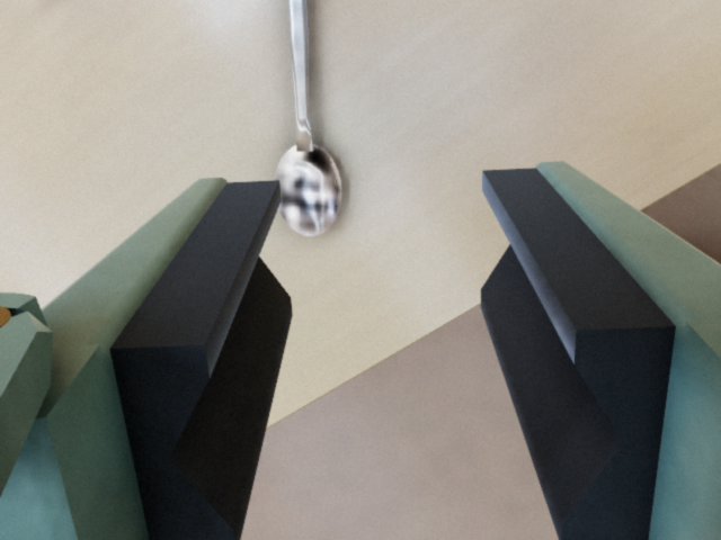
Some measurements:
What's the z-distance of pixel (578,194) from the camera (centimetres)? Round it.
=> The picture puts pixel (578,194) at a depth of 8 cm.
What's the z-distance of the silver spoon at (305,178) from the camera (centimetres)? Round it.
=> The picture puts the silver spoon at (305,178) at a depth of 29 cm.
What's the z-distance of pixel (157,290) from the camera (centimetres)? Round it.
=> The picture puts pixel (157,290) at a depth of 7 cm.
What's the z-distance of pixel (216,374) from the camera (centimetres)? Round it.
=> The picture puts pixel (216,374) at a depth of 7 cm.
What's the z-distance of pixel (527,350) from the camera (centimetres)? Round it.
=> The picture puts pixel (527,350) at a depth of 8 cm.
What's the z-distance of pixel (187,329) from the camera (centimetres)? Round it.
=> The picture puts pixel (187,329) at a depth of 6 cm.
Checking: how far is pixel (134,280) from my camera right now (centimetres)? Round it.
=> The camera is separated from pixel (134,280) by 7 cm.
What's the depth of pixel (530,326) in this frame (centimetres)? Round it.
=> Pixel (530,326) has a depth from the camera of 8 cm.
